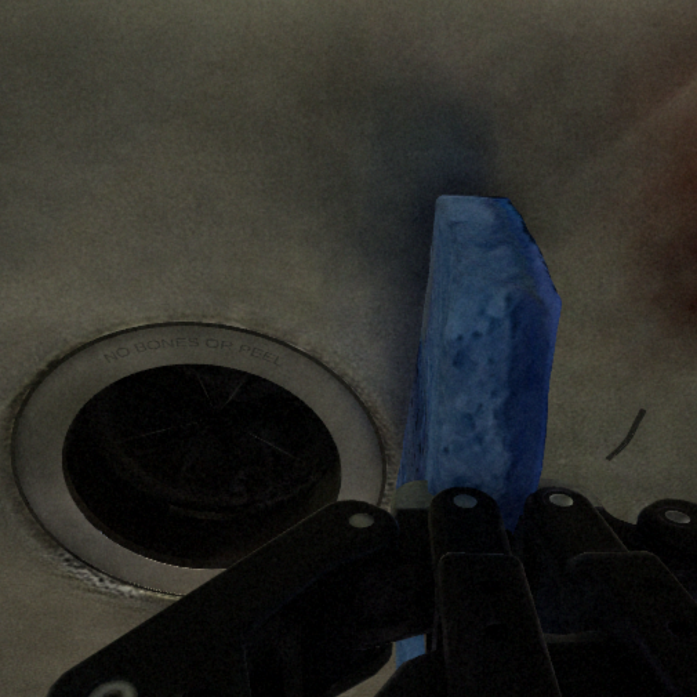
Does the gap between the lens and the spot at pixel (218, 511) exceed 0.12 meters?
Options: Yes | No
Yes
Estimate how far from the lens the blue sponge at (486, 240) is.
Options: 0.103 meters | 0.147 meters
0.147 meters
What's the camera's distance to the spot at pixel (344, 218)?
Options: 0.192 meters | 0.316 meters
0.192 meters
